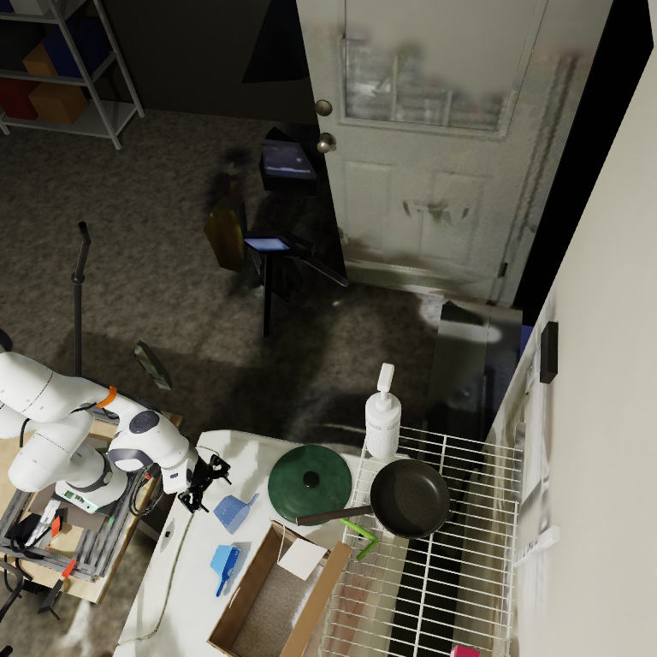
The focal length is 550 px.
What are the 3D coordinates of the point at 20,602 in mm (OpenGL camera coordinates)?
(-1352, -1202, -2426)

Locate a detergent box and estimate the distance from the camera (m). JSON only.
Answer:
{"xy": [299, 576], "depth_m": 1.217}

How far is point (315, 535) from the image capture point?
153.3 centimetres

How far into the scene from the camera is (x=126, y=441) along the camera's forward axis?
1.29m

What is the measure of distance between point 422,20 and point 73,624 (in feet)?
8.99

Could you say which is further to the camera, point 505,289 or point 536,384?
point 505,289

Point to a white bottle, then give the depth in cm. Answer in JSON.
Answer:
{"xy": [384, 422], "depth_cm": 115.3}

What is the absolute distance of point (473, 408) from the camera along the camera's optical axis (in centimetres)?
262.3

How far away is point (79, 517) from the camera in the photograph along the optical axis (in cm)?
169.4

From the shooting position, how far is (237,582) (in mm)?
1479

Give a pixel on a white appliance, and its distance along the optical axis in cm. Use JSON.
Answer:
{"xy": [158, 568], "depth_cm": 155.7}

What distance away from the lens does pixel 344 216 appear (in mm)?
2716

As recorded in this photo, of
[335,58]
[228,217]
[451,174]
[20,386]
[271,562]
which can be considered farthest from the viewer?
[228,217]

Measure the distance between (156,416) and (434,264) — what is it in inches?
74.82

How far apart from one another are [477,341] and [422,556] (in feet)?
3.60

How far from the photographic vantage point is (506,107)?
6.712 ft

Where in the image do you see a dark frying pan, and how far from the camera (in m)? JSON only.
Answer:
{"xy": [409, 488], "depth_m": 1.274}

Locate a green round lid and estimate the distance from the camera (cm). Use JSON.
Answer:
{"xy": [322, 490], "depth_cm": 158.0}

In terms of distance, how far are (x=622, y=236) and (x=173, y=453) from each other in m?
1.04

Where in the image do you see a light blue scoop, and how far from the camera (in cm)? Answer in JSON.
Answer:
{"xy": [218, 563], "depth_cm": 145.6}

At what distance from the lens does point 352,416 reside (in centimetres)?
281.6

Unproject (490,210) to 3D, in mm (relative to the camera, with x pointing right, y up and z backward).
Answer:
(722, 527, -2463)
